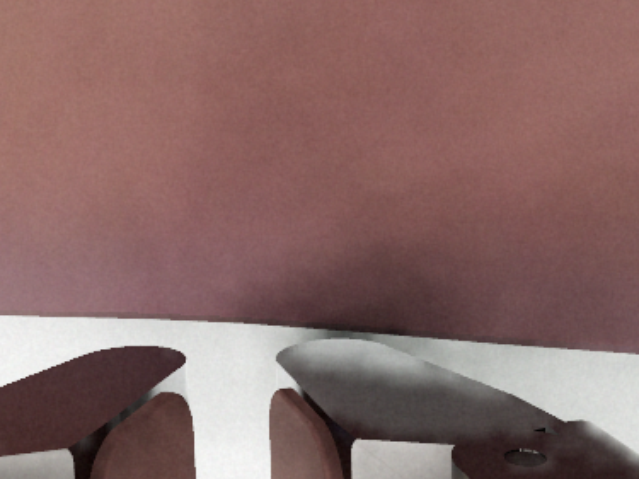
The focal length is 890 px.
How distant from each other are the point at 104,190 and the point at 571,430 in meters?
0.098

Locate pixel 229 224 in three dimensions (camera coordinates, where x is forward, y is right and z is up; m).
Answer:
(0.162, -0.017, 0.003)

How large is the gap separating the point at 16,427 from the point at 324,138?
65 millimetres

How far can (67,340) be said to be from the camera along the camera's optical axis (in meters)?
0.196

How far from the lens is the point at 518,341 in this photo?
14.6 cm

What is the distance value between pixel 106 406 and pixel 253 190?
46mm

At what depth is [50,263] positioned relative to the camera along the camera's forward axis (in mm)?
184

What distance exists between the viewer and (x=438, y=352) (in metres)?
0.159

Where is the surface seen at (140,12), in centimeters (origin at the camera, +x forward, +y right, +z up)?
(15.5, -3.2, 4.0)

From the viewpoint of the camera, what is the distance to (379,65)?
0.459 ft

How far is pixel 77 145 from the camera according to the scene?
0.170 m

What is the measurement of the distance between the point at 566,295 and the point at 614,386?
1.9cm

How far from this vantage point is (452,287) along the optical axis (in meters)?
0.148

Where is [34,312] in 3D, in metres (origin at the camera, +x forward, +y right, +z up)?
(0.190, -0.061, -0.016)

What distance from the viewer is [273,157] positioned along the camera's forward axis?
0.503 feet

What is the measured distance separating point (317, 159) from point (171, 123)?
0.029 m

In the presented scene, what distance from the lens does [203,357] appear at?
18.2 cm
